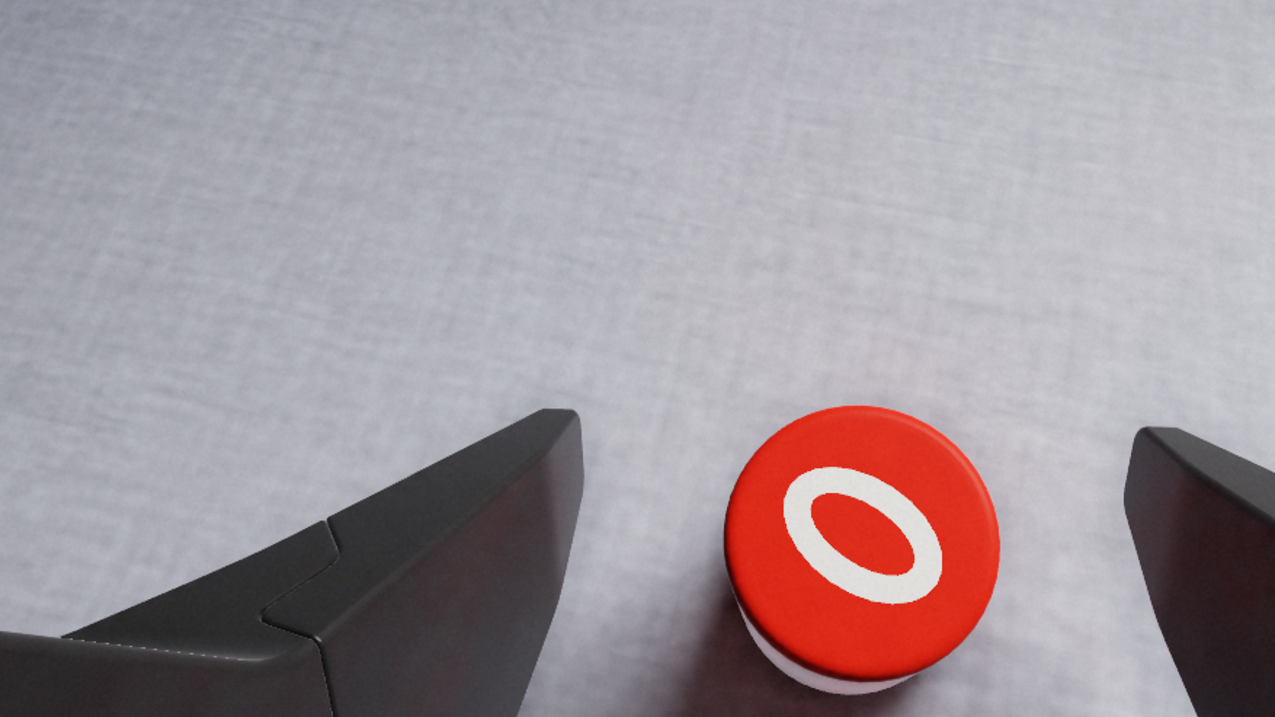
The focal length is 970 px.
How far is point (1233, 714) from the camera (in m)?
0.09
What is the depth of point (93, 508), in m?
0.13
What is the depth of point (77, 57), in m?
0.16
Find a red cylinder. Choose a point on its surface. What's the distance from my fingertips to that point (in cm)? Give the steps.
Where the fingertips would meet: at (853, 462), depth ≈ 11.0 cm
Red cylinder: at (820, 522), depth ≈ 9.9 cm
Forward = object depth - fingertip depth = 9.9 - 11.0 = -1.1 cm
Right of the fingertips ≈ -0.4 cm
Down from the fingertips ≈ 0.5 cm
Straight-line distance = √(forward² + right² + down²) = √((-1.1)² + (-0.4)² + 0.5²) = 1.3 cm
